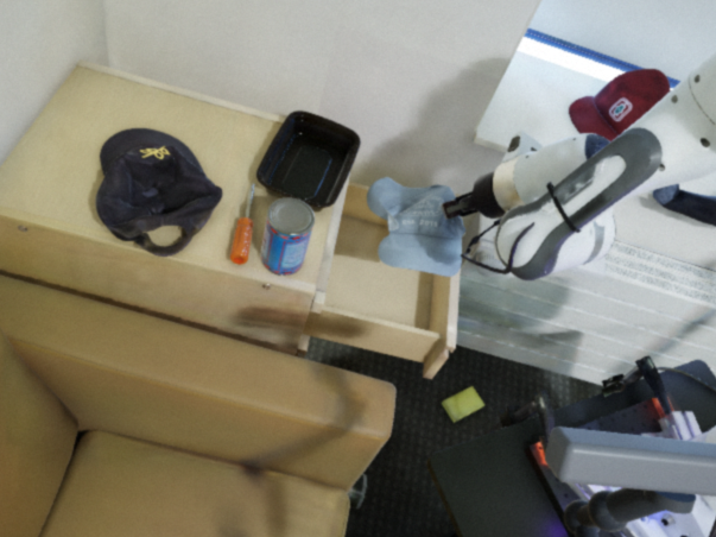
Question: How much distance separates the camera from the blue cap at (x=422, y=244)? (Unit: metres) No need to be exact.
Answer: 1.06

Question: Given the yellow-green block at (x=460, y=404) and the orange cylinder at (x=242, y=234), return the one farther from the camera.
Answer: yellow-green block

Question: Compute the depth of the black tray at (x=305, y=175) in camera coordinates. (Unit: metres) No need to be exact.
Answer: 1.19

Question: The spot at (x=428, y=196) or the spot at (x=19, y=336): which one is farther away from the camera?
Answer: spot at (x=428, y=196)

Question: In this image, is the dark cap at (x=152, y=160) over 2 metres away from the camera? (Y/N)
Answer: N

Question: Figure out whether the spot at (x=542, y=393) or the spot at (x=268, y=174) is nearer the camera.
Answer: spot at (x=542, y=393)

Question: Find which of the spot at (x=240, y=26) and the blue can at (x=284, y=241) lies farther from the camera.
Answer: spot at (x=240, y=26)

